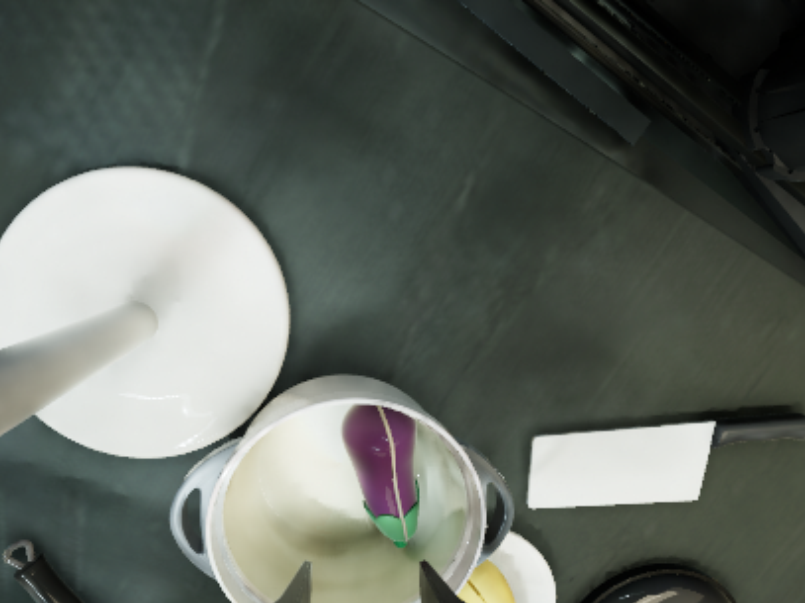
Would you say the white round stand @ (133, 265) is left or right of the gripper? From what I can see, left.
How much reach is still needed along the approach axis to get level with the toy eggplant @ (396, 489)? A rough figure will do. Around 5 cm forward.
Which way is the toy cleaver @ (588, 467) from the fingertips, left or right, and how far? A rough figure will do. Best guess: 13 cm right.
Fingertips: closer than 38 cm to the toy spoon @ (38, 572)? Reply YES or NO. YES
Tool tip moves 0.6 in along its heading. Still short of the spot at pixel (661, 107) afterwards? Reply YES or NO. YES
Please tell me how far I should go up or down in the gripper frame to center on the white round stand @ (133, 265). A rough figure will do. Move the gripper 12 cm up.
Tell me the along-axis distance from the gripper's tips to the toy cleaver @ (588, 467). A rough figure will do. 9 cm in the pointing direction.
